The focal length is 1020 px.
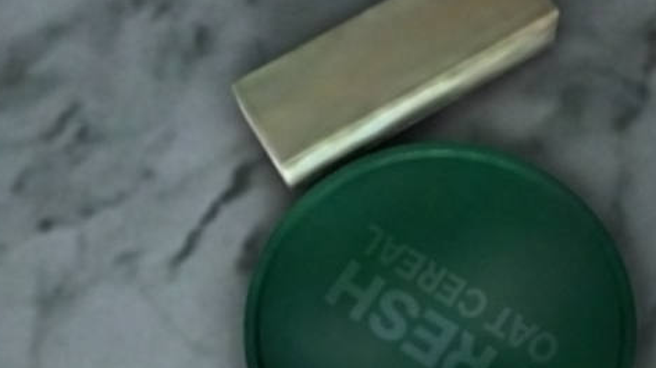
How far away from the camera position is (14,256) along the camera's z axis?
24.3cm

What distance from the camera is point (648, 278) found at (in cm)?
22.2

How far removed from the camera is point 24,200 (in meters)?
0.25

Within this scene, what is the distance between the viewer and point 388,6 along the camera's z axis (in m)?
0.24

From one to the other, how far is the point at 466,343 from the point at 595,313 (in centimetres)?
2.9

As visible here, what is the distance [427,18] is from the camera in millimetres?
237

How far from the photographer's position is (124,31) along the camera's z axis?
265mm

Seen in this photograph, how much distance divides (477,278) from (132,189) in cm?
8.5

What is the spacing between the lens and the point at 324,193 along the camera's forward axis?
234mm

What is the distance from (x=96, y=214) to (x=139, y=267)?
0.02 m

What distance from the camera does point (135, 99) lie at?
25.7 centimetres

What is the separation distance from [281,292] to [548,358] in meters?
0.06

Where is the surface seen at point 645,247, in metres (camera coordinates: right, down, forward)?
(0.072, 0.014, 0.225)

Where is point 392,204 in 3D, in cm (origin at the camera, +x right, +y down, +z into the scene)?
(1.5, 0.5, 23.1)
